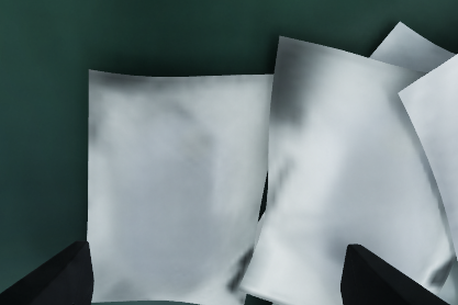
| sensor-to-point at column 428, row 52 distance | 13.0 centimeters. |
| sensor-to-point at column 197, row 103 distance | 13.3 centimeters. |
| gripper centering move for the point at column 428, row 52 | 5.8 centimeters right, then 4.0 centimeters up. |
